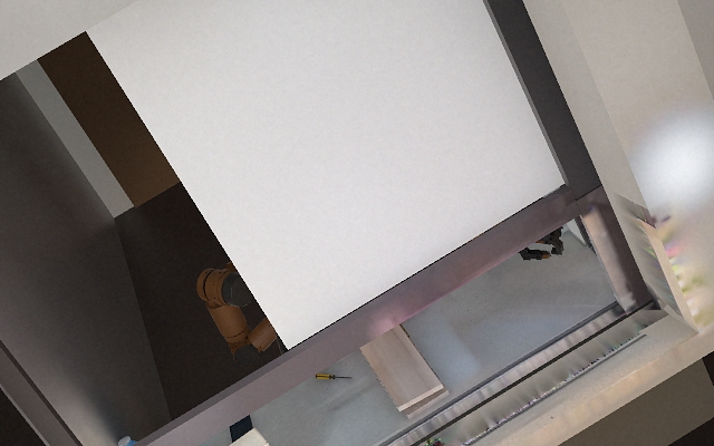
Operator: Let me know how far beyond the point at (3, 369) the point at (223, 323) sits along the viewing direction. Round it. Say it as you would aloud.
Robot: One hundred ten centimetres
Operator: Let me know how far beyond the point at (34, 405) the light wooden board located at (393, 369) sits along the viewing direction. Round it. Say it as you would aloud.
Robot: Seventy centimetres
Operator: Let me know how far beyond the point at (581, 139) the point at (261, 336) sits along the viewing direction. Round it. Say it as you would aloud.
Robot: Eighty-seven centimetres
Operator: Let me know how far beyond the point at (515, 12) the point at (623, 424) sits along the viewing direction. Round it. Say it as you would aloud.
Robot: Sixty-six centimetres
